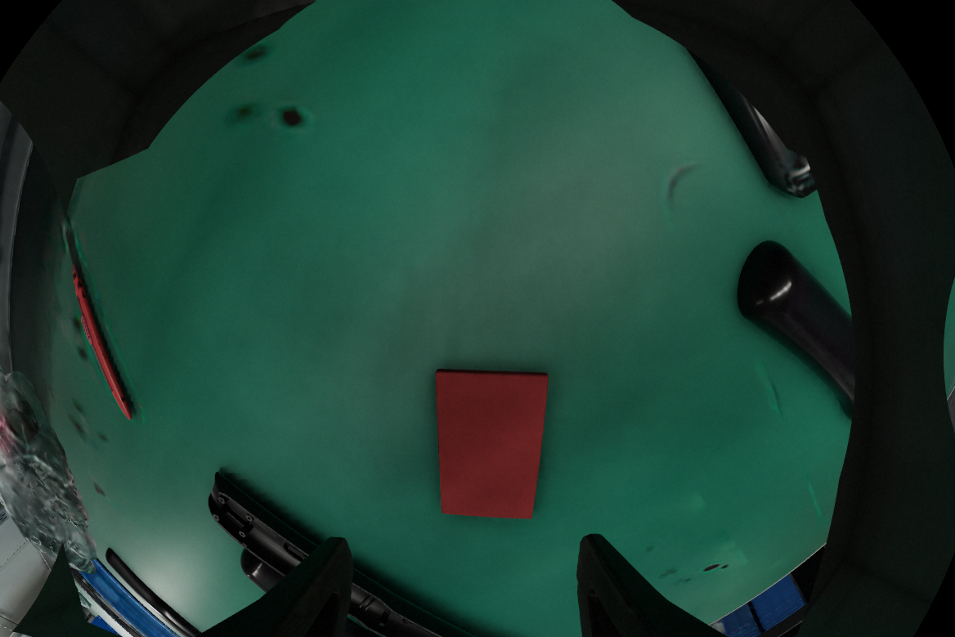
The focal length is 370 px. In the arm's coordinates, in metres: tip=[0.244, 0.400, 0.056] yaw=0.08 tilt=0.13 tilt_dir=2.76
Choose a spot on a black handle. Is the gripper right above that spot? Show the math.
Black handle: pixel (830, 347)
Where the gripper would land: (479, 456)
Gap right in the picture ≈ 0.141 m
Gap up in the picture ≈ 0.055 m
Picture right, in the arm's axes = (cos(yaw), sin(yaw)) = (cos(0.08), sin(0.08)) = (0.997, 0.080)
Picture up, in the arm's axes = (-sin(yaw), cos(yaw)) = (-0.080, 0.997)
Move = gap right × picture right + gap up × picture up = 0.141 × (0.997, 0.080) + 0.055 × (-0.080, 0.997) = (0.136, 0.066) m
Goal = tip + move = (0.244, 0.400) + (0.136, 0.066) = (0.380, 0.466) m
Distance to move = √(0.136² + 0.066²) = 0.151 m
Lined up (within 0.02 m)? 0.151 ≥ 0.02, so no
